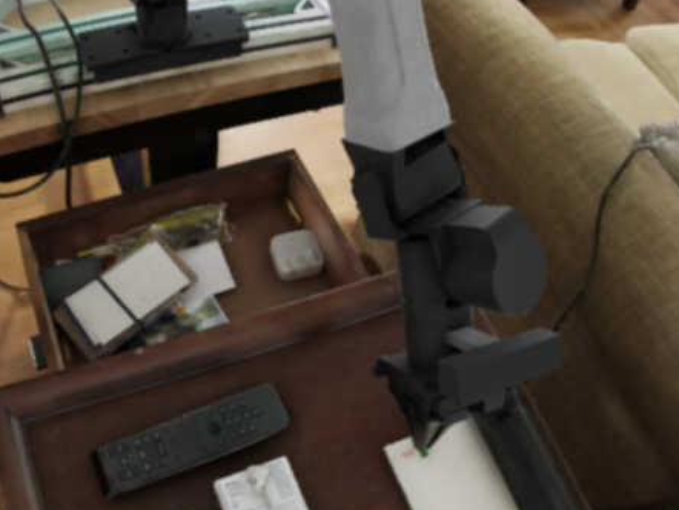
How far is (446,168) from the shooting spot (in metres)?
0.485

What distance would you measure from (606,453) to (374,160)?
2.344 ft

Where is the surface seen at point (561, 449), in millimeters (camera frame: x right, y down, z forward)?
(376, 318, 1034)

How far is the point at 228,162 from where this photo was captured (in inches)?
65.23

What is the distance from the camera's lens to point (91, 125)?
733mm

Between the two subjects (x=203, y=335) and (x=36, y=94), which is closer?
(x=203, y=335)

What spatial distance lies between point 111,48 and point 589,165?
618 millimetres

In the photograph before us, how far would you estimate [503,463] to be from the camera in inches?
23.88

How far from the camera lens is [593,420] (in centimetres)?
95.1

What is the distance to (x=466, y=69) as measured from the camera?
94.4 cm

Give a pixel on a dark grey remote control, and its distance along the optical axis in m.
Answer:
(249, 409), 0.589 m

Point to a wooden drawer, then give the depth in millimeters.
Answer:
(263,175), 852 millimeters

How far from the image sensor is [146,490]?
552 mm

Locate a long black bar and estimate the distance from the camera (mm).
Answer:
(521, 452), 599 mm

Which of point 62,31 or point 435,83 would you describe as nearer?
point 435,83

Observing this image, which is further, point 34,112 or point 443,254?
point 34,112

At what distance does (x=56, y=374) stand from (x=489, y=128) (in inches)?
25.97

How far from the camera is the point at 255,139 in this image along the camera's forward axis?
5.638 feet

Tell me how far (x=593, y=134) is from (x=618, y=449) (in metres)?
0.455

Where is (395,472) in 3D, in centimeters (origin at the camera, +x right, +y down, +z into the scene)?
(5.7, 20.3, 60.1)
